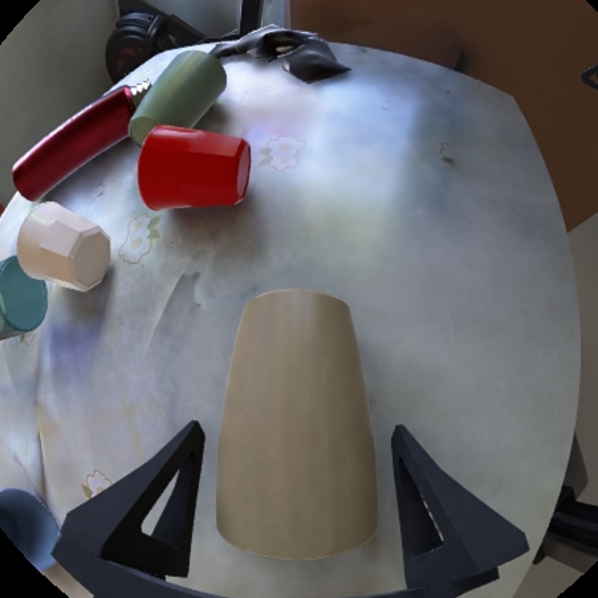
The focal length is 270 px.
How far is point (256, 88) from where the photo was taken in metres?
0.25

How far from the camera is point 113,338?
0.16 meters

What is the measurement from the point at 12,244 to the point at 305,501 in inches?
16.04

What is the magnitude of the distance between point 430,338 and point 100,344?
22.2 centimetres

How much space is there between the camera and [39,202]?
0.722 ft

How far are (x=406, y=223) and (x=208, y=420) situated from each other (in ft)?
0.60

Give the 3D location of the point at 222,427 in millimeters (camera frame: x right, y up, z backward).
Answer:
(-31, -51, -97)

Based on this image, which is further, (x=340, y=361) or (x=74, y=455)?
(x=74, y=455)

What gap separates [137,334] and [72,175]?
250 millimetres

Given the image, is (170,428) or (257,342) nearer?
(257,342)

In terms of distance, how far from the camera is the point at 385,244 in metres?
0.17

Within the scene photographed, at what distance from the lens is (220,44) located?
294mm

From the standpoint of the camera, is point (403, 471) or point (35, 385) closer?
point (403, 471)

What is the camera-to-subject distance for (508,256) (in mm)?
166

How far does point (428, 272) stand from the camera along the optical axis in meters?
0.17

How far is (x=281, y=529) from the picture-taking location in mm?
66

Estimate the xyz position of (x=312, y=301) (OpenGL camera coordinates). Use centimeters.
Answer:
(0.5, -0.1, -10.7)
